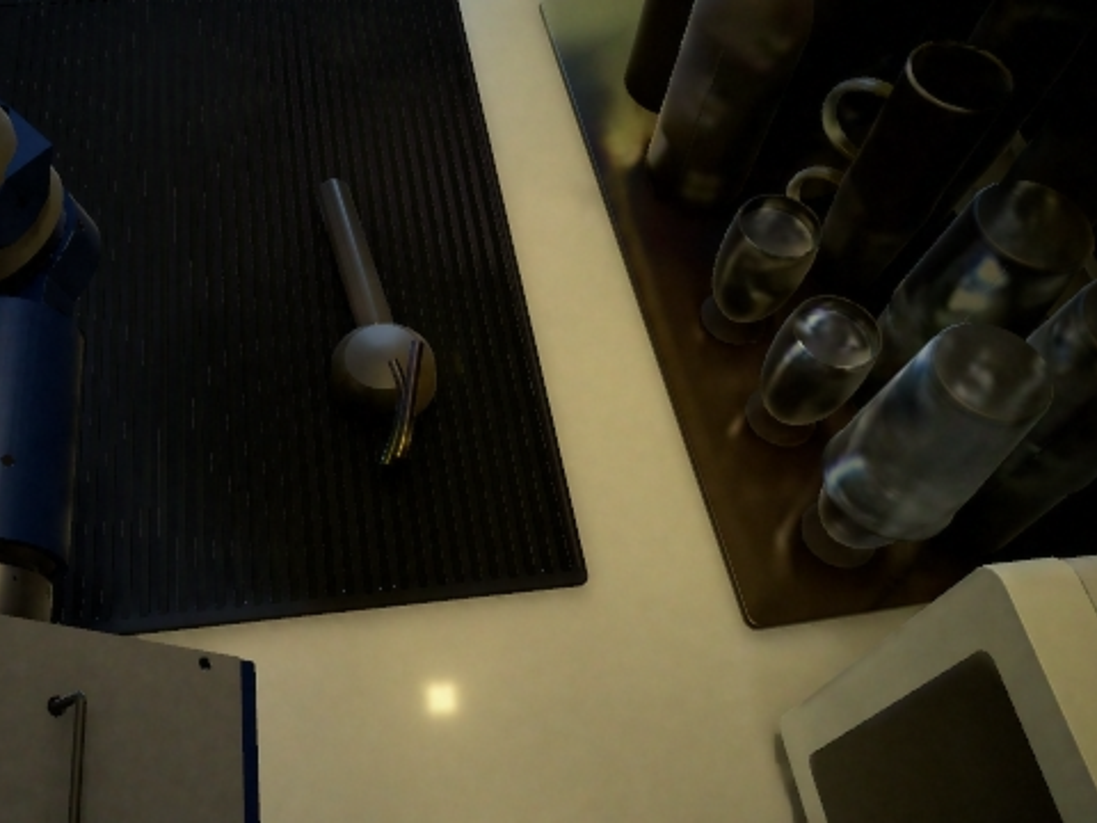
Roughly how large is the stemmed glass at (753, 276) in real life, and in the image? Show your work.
Real span: about 11.3 cm
Edges: (721, 342), (793, 199)
Span in the image = sqrt((793 - 721)^2 + (342 - 199)^2) = 160 px
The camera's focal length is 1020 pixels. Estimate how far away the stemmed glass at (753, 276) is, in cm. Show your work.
Depth = focal length * real span / span in the image = 1020 * 11.3 / 160 = 72.0 cm
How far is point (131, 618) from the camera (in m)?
0.614
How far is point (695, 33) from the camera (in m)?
0.687
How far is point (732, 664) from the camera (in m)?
0.620
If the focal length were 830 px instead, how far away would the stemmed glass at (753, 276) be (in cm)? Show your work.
Depth = focal length * real span / span in the image = 830 * 11.3 / 160 = 58.6 cm
